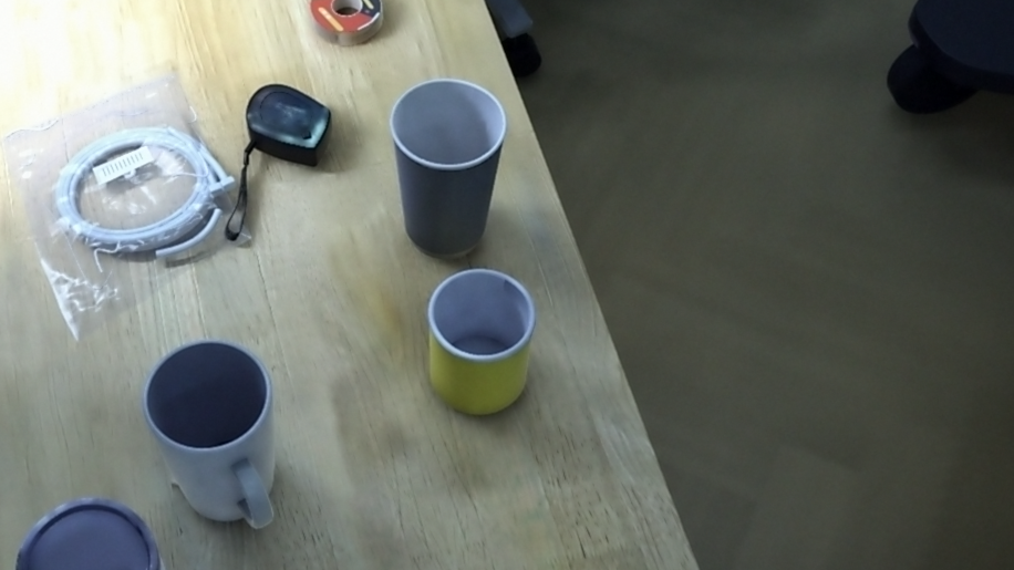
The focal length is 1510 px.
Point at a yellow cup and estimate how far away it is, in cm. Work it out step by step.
Pixel: (492, 377)
Endpoints: (481, 269), (481, 413)
Size in the image = 413 - 269 = 144 px
Actual size: about 10.8 cm
Depth = focal length * actual size / size in the image = 1510 * 10.8 / 144 = 113.3 cm
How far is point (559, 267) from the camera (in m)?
1.19
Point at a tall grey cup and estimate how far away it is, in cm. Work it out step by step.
Pixel: (449, 204)
Endpoints: (395, 157), (494, 179)
Size in the image = sqrt((494 - 395)^2 + (179 - 157)^2) = 101 px
Actual size: about 7.6 cm
Depth = focal length * actual size / size in the image = 1510 * 7.6 / 101 = 113.6 cm
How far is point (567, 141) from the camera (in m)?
2.15
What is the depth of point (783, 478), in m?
1.82
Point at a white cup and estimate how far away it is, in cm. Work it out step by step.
Pixel: (186, 401)
Endpoints: (151, 433), (274, 433)
Size in the image = 274 - 151 = 123 px
Actual size: about 8.4 cm
Depth = focal length * actual size / size in the image = 1510 * 8.4 / 123 = 103.1 cm
